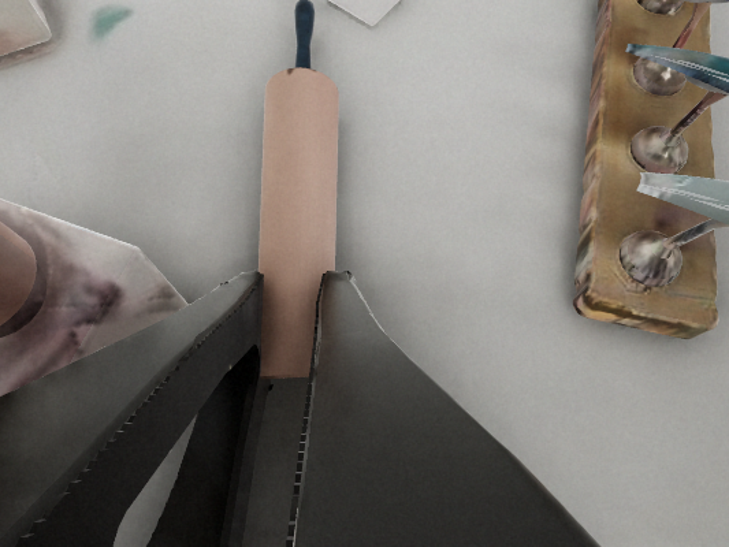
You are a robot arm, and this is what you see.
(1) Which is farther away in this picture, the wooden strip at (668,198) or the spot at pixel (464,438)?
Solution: wooden strip at (668,198)
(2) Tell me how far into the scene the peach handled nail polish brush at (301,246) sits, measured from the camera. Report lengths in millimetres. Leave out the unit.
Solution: 93
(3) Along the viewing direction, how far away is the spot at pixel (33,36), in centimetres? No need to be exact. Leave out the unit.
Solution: 12
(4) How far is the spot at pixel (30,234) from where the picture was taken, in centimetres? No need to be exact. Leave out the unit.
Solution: 8
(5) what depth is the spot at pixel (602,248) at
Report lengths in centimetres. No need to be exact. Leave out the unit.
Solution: 10
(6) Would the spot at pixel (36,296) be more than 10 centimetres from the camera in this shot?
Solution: no
